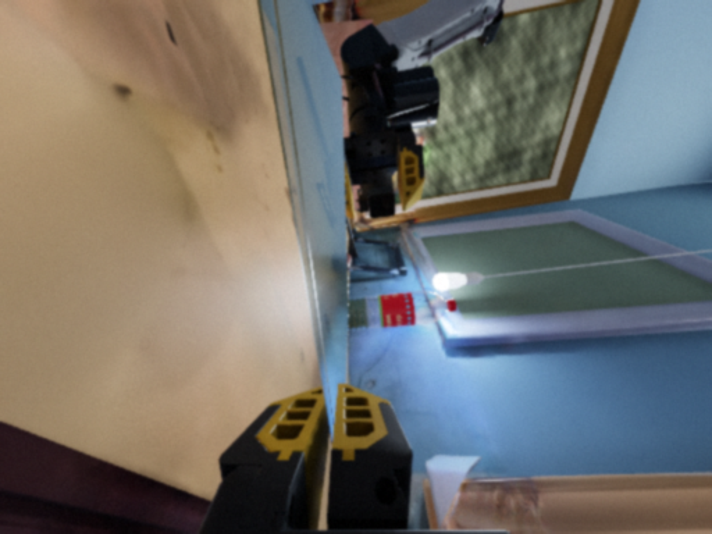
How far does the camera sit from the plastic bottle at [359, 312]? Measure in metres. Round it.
0.52 m
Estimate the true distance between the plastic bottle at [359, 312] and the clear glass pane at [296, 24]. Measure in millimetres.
502 mm
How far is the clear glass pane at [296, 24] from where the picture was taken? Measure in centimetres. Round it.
4 cm
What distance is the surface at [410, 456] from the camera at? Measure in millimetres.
68 mm
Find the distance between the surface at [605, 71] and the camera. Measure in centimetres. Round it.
89 cm
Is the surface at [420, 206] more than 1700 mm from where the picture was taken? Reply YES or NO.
NO
